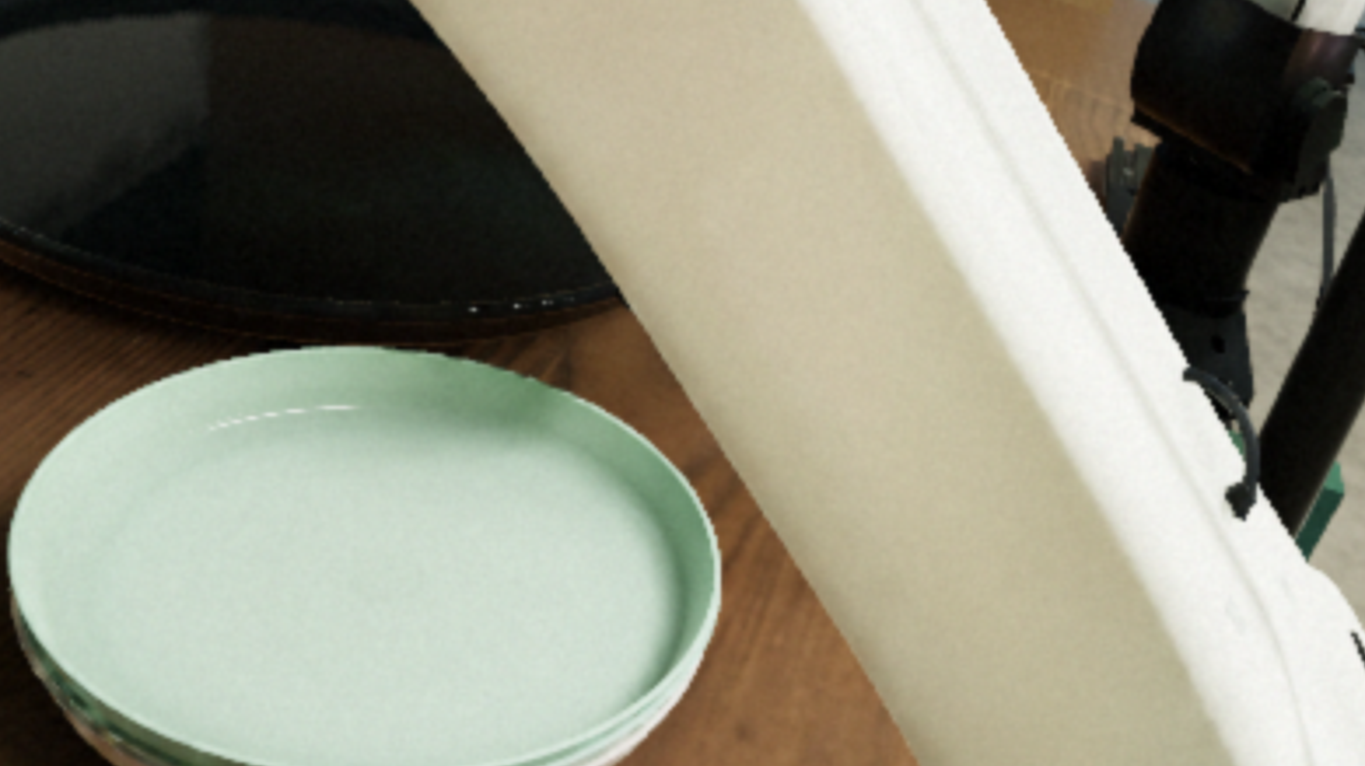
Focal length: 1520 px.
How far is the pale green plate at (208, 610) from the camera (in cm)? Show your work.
True size: about 18.5 cm
Opposite edges: (11, 570), (720, 570)
Apparent size = 720 - 11 = 709 px
Distance = focal length * true size / apparent size = 1520 * 18.5 / 709 = 39.7 cm
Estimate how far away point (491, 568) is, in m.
0.45
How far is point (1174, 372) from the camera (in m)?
0.21
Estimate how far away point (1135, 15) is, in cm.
120.7
